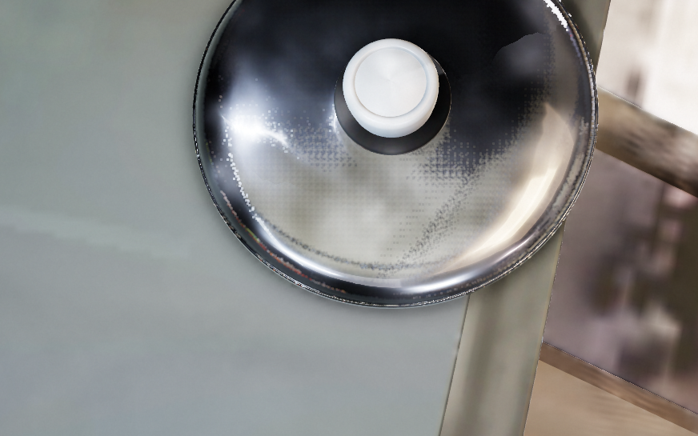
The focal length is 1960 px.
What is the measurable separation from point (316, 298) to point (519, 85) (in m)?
0.08

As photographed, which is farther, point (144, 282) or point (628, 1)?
point (628, 1)

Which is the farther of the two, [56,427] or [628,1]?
[628,1]

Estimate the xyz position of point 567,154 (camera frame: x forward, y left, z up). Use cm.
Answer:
(54.8, -6.1, 1.8)

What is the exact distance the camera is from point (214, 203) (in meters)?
0.56

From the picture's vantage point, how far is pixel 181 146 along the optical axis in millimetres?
566

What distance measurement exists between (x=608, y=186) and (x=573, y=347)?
0.07 metres

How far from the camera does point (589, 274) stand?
768mm

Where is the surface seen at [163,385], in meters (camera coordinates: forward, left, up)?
(0.548, 0.052, -0.047)

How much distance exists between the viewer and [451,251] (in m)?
0.54

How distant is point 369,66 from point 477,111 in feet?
0.11

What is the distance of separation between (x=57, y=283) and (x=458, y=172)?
0.388ft

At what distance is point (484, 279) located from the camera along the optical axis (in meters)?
0.54

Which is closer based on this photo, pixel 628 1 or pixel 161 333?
pixel 161 333

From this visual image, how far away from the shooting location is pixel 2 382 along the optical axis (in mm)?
551

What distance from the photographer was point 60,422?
54.7 centimetres

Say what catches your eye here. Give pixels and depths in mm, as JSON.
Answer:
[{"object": "black round pot lid", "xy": [330, 81], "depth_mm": 554}]

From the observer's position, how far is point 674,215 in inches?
30.41
